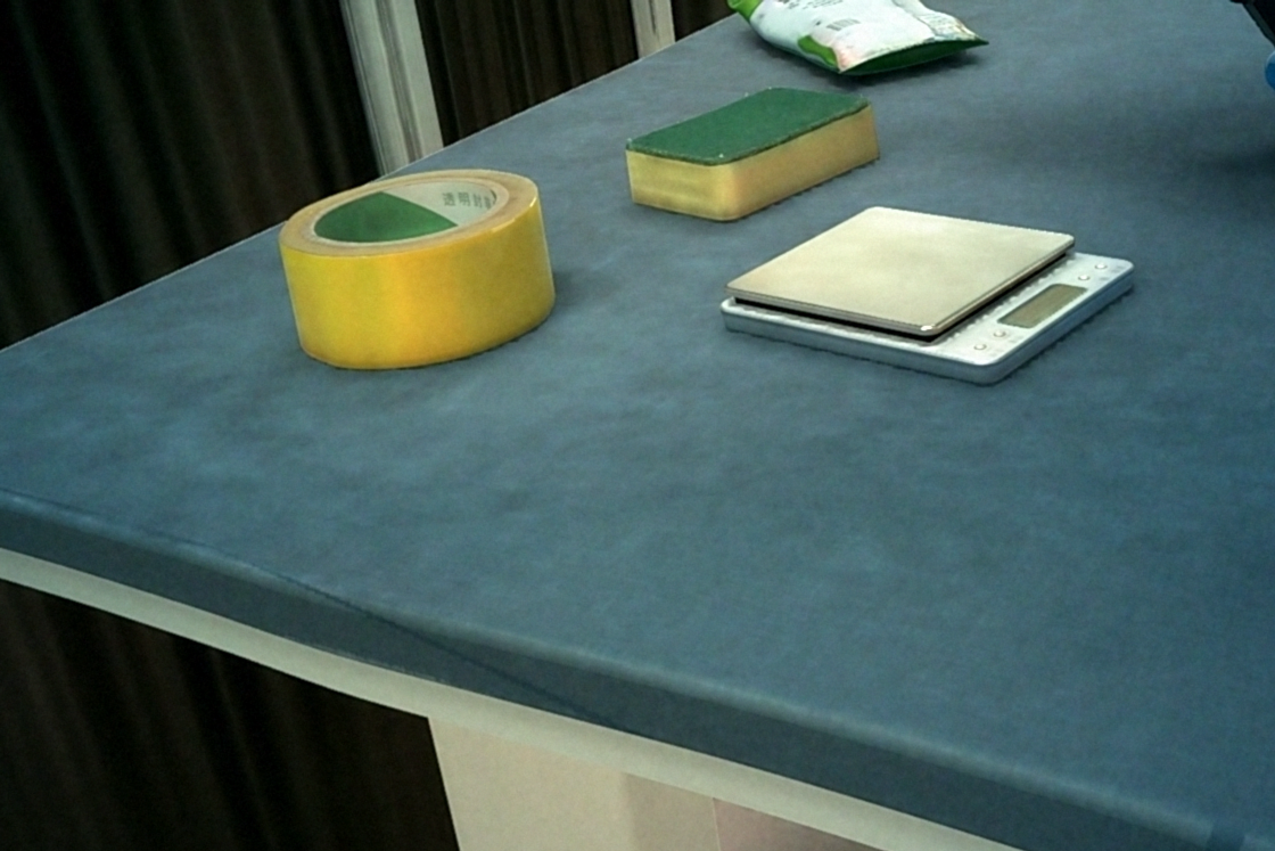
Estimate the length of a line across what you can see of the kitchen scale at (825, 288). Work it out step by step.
Physical size ≈ 12.9 cm
Edge pixels: (753, 269), (1087, 318)
Size in pixels = sqrt((1087 - 753)^2 + (318 - 269)^2) = 338 px
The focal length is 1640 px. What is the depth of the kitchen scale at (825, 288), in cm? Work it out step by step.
Depth = focal length * physical size / size in pixels = 1640 * 12.9 / 338 = 62.6 cm
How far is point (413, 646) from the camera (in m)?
0.474
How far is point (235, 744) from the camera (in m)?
0.979
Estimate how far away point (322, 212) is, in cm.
67.0
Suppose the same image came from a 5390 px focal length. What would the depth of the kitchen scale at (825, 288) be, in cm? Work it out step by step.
Depth = focal length * physical size / size in pixels = 5390 * 12.9 / 338 = 205.7 cm
